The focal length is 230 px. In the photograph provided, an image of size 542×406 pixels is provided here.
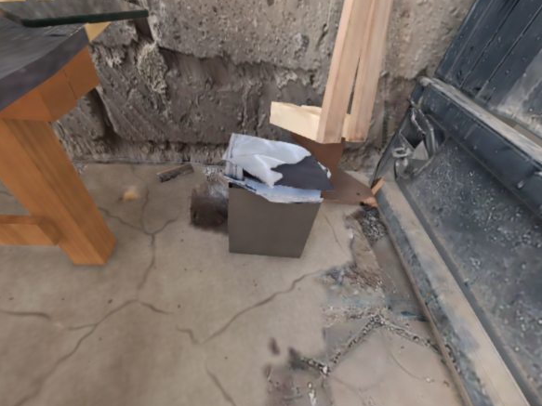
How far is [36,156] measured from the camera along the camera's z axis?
0.342 metres

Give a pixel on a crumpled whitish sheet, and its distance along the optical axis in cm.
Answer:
(240, 150), 47.9 cm

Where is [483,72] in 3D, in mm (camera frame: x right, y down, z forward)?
(391, -239, 403)

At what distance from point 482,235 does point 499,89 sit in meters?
0.254

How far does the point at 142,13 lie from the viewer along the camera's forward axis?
14.63 inches

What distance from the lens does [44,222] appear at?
41.0cm

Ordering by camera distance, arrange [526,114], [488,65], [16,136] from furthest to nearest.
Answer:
[488,65]
[526,114]
[16,136]

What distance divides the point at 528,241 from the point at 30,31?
2.344ft

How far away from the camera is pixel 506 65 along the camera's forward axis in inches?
14.38

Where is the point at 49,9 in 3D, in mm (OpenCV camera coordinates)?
(-280, -247, 311)

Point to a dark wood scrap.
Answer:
[179,171]

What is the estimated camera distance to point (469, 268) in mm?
424

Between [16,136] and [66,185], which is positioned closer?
[16,136]

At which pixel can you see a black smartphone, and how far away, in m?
(112, 6), 0.362 m

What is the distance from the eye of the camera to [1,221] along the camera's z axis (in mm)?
394

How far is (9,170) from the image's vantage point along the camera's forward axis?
13.57 inches

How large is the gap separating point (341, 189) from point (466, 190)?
349mm

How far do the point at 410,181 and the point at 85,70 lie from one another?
2.303 feet

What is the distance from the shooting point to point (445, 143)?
49.9cm

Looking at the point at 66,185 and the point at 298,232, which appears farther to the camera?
the point at 298,232
